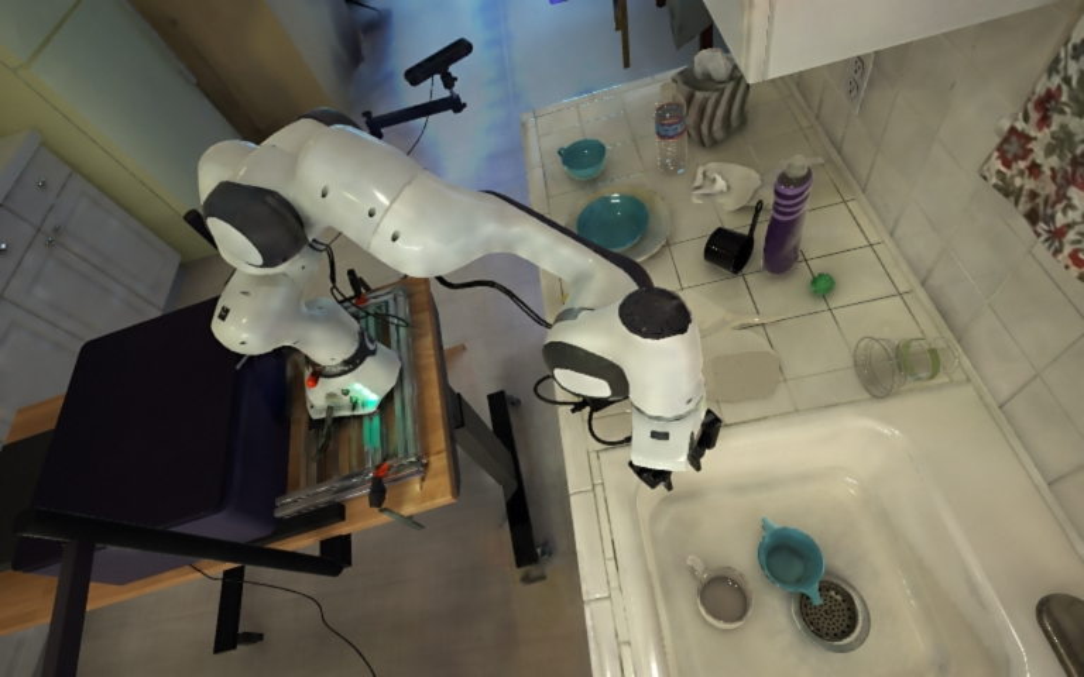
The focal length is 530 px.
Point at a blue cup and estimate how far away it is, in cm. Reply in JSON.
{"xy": [799, 571], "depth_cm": 89.5}
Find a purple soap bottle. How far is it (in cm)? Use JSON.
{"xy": [796, 200], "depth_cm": 81.2}
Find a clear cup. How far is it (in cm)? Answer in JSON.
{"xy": [878, 360], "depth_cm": 82.9}
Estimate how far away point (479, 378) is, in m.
2.105
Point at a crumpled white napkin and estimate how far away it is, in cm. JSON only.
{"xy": [724, 186], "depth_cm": 107.3}
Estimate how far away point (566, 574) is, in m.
1.653
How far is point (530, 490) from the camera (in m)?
1.821
